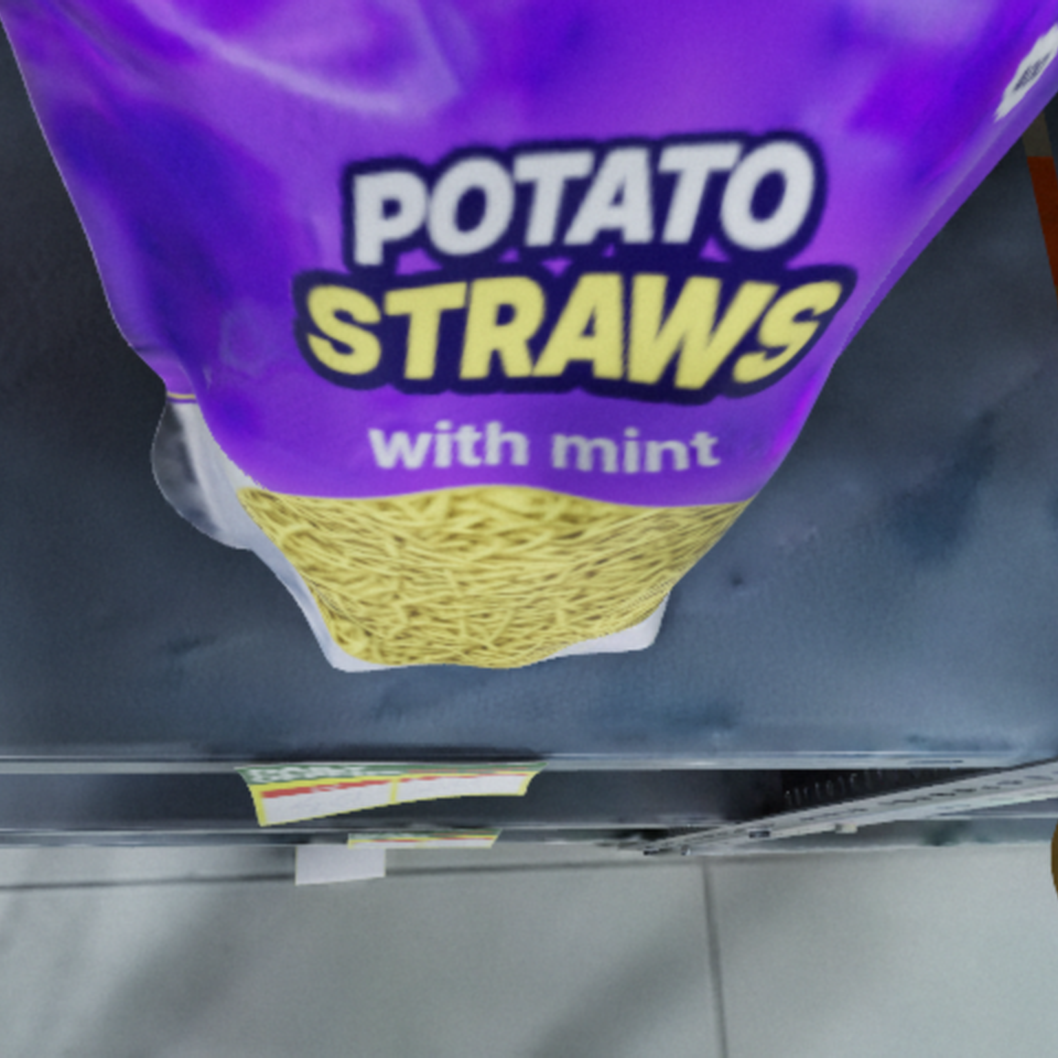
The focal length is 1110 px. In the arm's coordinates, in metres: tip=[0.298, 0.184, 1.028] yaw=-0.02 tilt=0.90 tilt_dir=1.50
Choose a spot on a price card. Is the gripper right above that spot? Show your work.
Price card: pixel (285, 799)
Spot straight below the gripper: (419, 878)
Error right in the picture ≈ -0.051 m
Error up in the picture ≈ 0.020 m
Picture right, in the arm's axes = (cos(yaw), sin(yaw)) = (cos(-0.02), sin(-0.02)) = (1.000, -0.020)
Picture up, in the arm's axes = (-sin(yaw), cos(yaw)) = (0.020, 1.000)
Move = error right * picture right + error up * picture up = -0.051 * (1.000, -0.020) + 0.020 * (0.020, 1.000) = (-0.051, 0.021) m
New position = tip + move = (0.298, 0.184) + (-0.051, 0.021) = (0.247, 0.205) m
Length of the move = sqrt((-0.051)^2 + 0.021^2) = 0.055 m
Lined up (within 0.02 m)? 0.055 >= 0.02, so no
